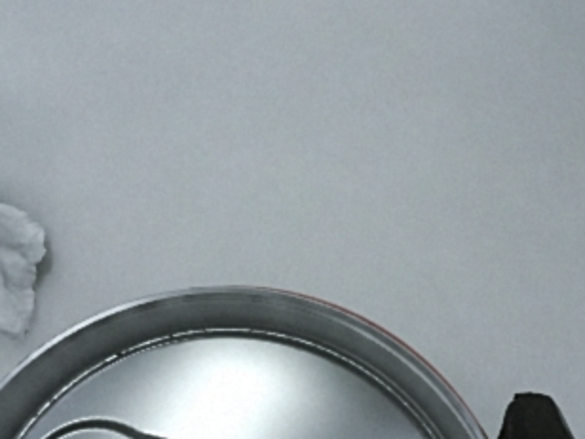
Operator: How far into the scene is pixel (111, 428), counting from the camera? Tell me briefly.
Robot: About 97 mm from the camera.
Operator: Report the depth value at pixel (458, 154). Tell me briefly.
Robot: I'd say 276 mm.
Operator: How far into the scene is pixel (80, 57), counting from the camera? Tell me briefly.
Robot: I'd say 281 mm.
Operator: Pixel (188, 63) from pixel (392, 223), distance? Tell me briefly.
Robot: My estimate is 67 mm.
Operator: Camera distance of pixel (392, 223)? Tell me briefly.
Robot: The camera is 273 mm from pixel (392, 223).
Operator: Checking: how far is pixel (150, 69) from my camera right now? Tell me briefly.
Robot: It's roughly 280 mm from the lens.
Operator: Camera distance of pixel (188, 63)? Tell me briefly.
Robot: Pixel (188, 63) sits about 280 mm away.
